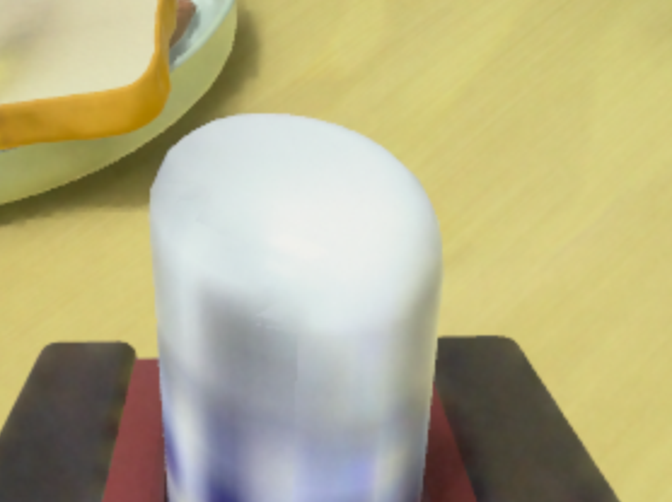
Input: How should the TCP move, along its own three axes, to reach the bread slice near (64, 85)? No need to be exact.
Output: 6cm left, 3cm down, 33cm forward
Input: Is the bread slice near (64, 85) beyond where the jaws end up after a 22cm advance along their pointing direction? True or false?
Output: true
